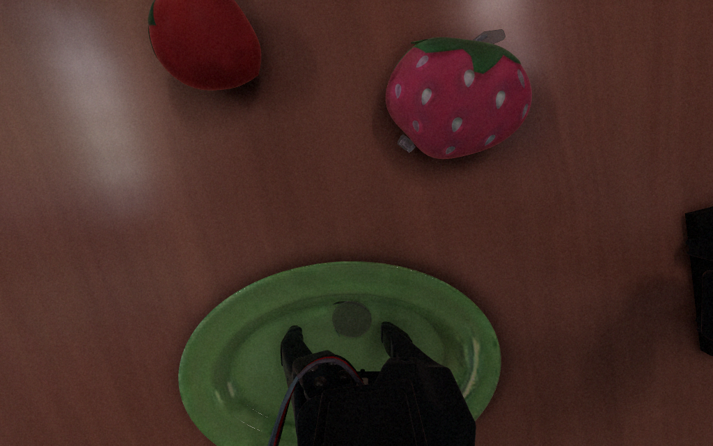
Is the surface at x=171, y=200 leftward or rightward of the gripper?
Left, that's it.
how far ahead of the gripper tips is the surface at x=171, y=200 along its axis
Around 1.6 centimetres to go.
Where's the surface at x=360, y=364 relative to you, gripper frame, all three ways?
Roughly 0.0 centimetres right, 3.3 centimetres down and 0.8 centimetres forward.
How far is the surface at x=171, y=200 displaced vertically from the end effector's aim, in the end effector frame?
I'd say 8.4 centimetres up.
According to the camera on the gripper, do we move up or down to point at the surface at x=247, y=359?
Go down to aim at the surface at x=247, y=359.
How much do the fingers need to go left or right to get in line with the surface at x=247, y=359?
Approximately 8.2 centimetres left.
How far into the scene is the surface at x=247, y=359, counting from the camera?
It's 22.7 centimetres away.
